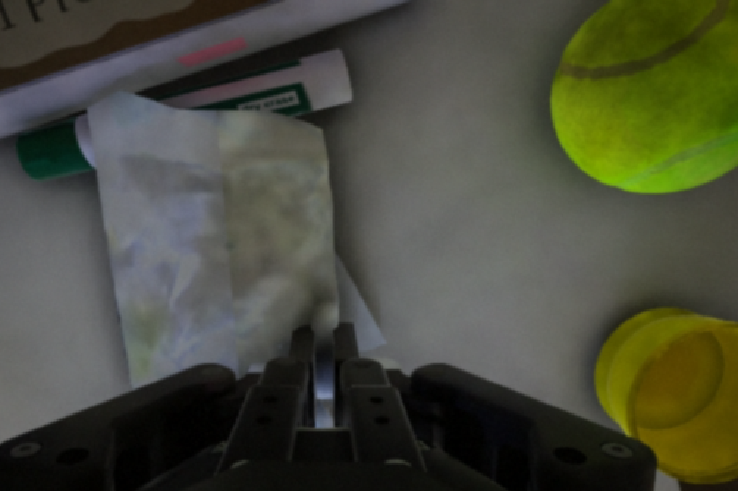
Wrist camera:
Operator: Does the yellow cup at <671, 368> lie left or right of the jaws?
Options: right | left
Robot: right
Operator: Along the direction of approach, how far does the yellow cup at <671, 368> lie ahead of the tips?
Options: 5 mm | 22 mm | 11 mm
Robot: 22 mm
